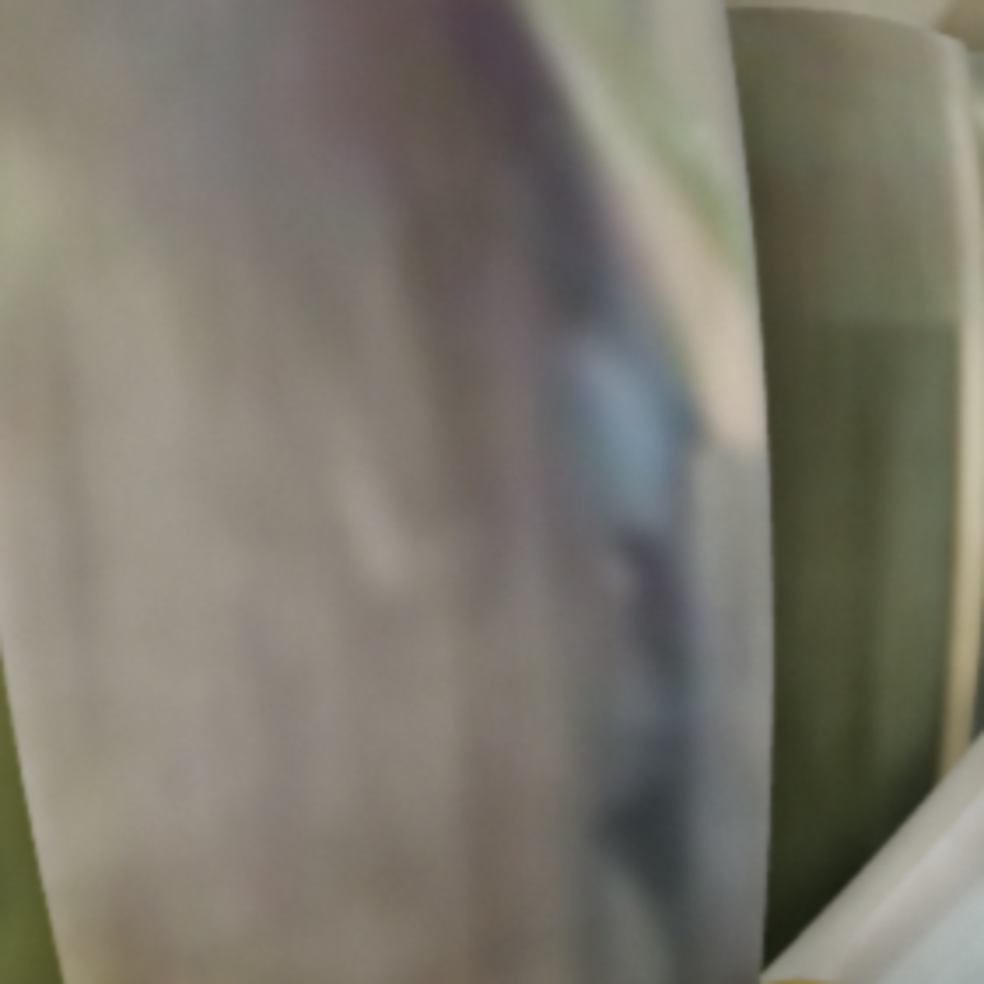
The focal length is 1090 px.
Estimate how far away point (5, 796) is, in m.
0.10
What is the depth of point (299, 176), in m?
0.07
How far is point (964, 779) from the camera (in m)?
0.10
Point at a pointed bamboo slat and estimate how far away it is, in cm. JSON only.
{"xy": [499, 446], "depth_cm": 6.9}
